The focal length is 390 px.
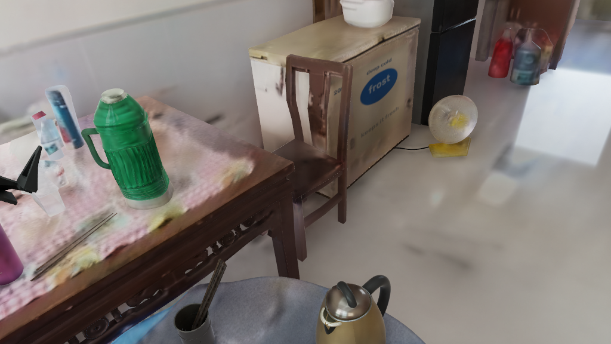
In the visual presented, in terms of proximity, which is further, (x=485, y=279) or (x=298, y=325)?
(x=485, y=279)

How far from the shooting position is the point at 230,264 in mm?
2029

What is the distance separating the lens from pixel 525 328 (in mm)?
1619

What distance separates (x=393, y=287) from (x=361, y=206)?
62.7cm

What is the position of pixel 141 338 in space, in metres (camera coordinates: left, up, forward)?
(0.427, -0.435, 1.014)

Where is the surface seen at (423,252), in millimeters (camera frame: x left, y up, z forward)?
(-611, -416, 2016)

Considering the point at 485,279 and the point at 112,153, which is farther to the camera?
the point at 485,279

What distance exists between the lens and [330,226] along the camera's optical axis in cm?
222.9

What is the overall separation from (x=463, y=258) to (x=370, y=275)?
1.582ft

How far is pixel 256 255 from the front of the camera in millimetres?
2072

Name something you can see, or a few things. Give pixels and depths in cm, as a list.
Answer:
- green thermos flask (119, 129): 99.2 cm
- gold electric kettle (339, 325): 80.4 cm

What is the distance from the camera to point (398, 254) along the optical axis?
2012 mm

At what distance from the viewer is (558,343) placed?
5.102 ft

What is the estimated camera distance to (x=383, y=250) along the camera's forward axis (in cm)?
204.4

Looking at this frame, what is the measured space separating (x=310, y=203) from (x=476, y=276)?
3.323ft

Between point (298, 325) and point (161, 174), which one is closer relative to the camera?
point (298, 325)

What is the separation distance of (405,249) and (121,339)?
1436 mm

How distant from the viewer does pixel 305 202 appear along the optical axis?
2.437 m
